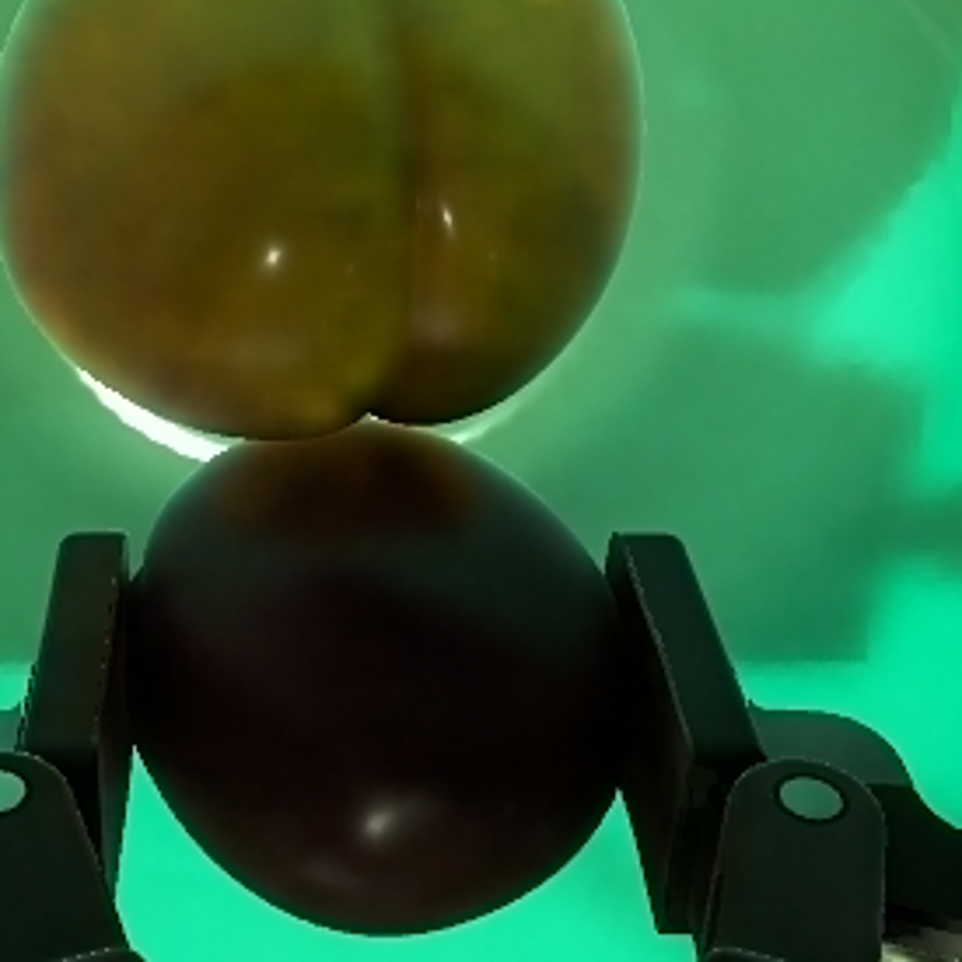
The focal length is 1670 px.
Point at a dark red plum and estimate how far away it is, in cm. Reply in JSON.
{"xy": [302, 729], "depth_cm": 14.7}
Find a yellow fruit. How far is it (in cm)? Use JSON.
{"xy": [257, 187], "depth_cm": 13.1}
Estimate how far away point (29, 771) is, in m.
0.133
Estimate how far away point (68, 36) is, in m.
0.138
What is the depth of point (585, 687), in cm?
15.1
